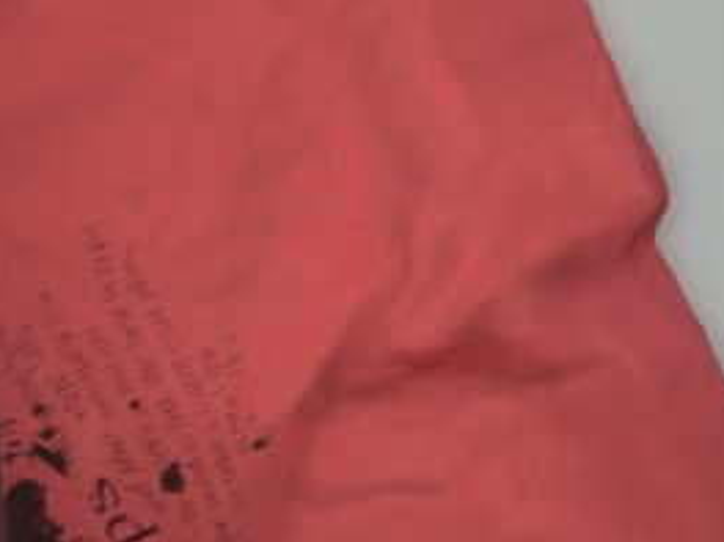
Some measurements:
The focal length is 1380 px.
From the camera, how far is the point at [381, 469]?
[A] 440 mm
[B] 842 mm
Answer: A
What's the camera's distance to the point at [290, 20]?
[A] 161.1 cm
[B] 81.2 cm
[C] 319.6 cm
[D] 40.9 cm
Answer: D
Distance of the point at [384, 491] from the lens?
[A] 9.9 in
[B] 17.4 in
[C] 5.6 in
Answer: B
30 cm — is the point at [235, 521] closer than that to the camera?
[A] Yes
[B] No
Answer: B
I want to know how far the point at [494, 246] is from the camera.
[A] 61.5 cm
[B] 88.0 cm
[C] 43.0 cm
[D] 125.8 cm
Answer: C
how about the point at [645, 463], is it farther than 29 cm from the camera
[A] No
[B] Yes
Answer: B
